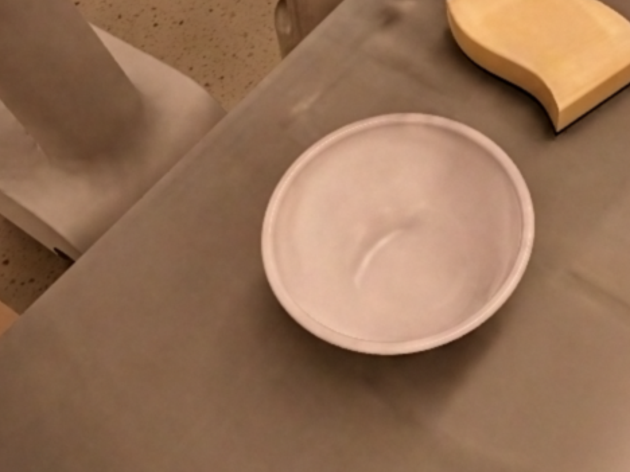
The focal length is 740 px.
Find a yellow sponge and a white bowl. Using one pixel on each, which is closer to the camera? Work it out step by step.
Yellow sponge: pixel (513, 4), depth ≈ 46.4 cm
White bowl: pixel (436, 265), depth ≈ 40.1 cm
Compare the depths: 40.1 < 46.4
Closer to the camera: white bowl
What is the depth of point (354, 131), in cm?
37.9
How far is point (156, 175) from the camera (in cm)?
124.6
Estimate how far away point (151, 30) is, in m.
1.779
